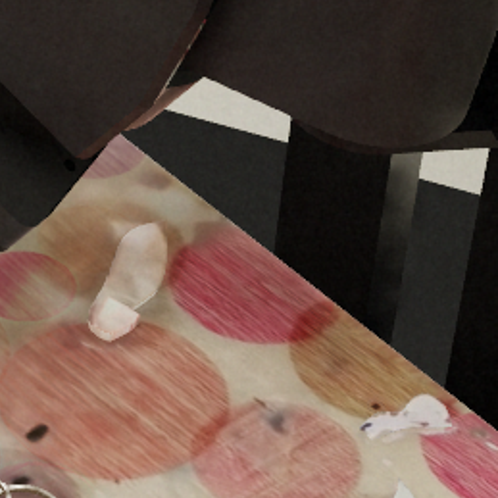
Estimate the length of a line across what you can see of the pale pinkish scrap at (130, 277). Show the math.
Physical size ≈ 1.7 cm
Endpoints: (109, 268), (157, 289)
Size in pixels = √((157 − 109)² + (289 − 268)²) = 52 px
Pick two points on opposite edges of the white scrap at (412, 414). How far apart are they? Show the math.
Physical size ≈ 2.7 cm
Endpoints: (363, 423), (446, 408)
Size in pixels = √((446 − 363)² + (423 − 408)²) = 84 px
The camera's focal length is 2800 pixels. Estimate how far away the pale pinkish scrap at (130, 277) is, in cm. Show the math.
Depth = focal length × physical size / size in pixels = 2800 × 1.7 / 52 = 91.5 cm
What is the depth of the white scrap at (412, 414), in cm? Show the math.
Depth = focal length × physical size / size in pixels = 2800 × 2.7 / 84 = 90.0 cm
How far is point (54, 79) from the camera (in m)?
0.757
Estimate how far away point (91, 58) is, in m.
0.746
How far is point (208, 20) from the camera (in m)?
0.731
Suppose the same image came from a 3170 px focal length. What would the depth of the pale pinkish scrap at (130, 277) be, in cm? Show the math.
Depth = focal length × physical size / size in pixels = 3170 × 1.7 / 52 = 103.6 cm
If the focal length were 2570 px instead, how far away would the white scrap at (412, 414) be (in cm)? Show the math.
Depth = focal length × physical size / size in pixels = 2570 × 2.7 / 84 = 82.6 cm
